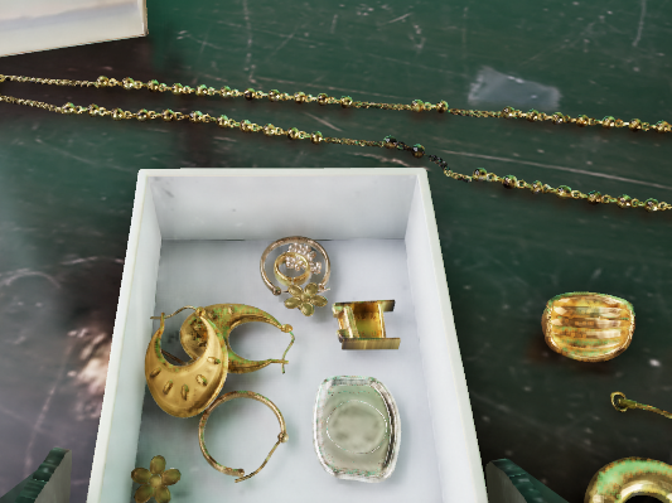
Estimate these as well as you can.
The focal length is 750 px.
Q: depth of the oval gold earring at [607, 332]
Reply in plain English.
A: Close to 16.7 cm.
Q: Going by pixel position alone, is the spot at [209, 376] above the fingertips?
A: Yes.
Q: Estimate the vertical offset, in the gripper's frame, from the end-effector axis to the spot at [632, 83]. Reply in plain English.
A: For the arm to point straight at the spot at [632, 83], its up/down shift in the tool frame is 6.0 cm up.
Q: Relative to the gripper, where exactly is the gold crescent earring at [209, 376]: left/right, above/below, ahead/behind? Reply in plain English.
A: Move the gripper 1.4 cm left, 0.8 cm up and 1.7 cm forward.
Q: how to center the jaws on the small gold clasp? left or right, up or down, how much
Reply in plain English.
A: Translate 2.0 cm right and 1.2 cm up.
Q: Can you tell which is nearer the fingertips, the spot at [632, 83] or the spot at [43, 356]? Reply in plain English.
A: Pretty sure it's the spot at [43, 356].
